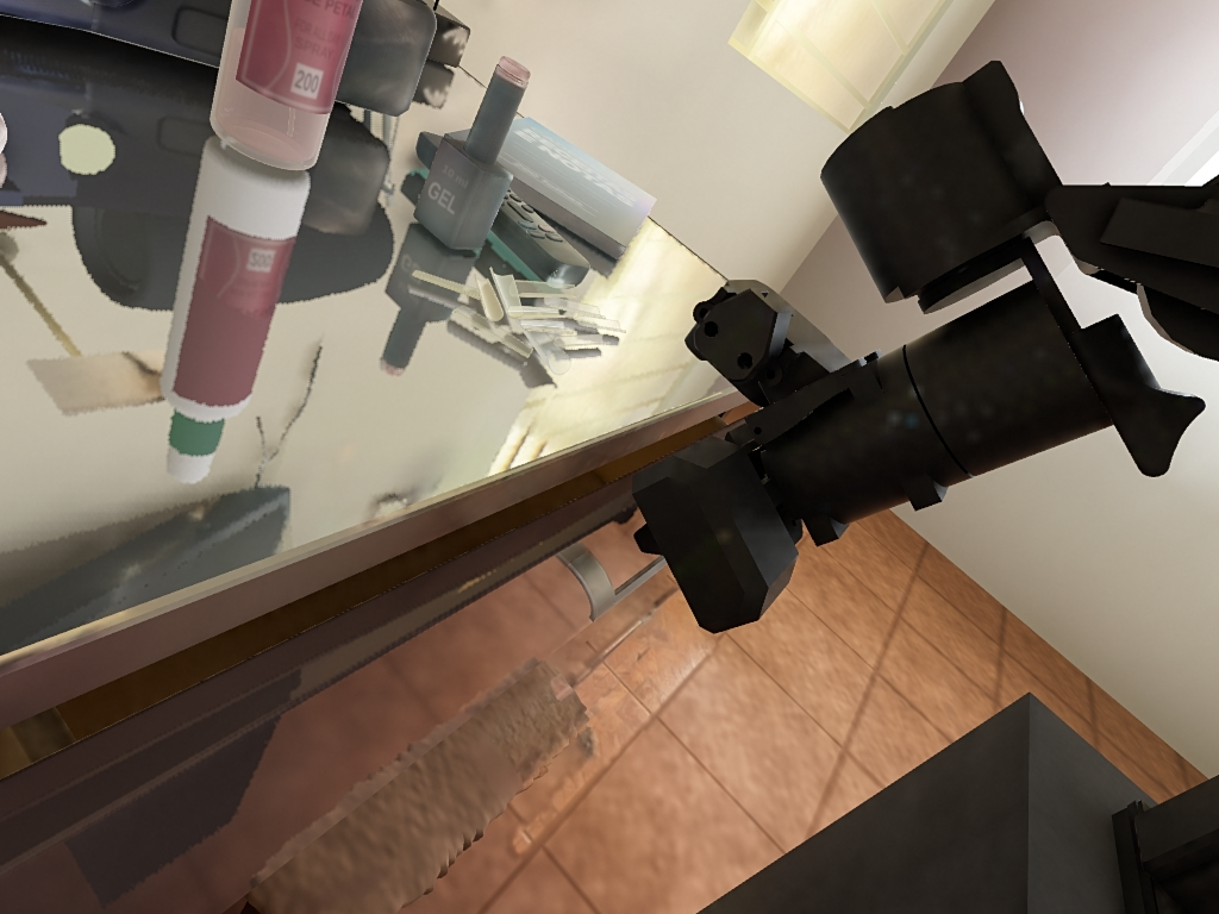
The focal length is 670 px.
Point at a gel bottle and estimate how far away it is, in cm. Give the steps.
Location: (469, 205)
Edges: (440, 241), (476, 159)
Apparent span = √((476 - 440)² + (241 - 159)²) = 90 px
True span ≈ 4.5 cm
Depth = focal length · true span / apparent span = 670 · 4.5 / 90 = 33.5 cm
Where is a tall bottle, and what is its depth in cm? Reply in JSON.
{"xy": [279, 130], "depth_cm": 29.9}
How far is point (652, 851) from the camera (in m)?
1.086
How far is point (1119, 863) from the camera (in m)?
0.245
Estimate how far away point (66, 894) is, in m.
0.149
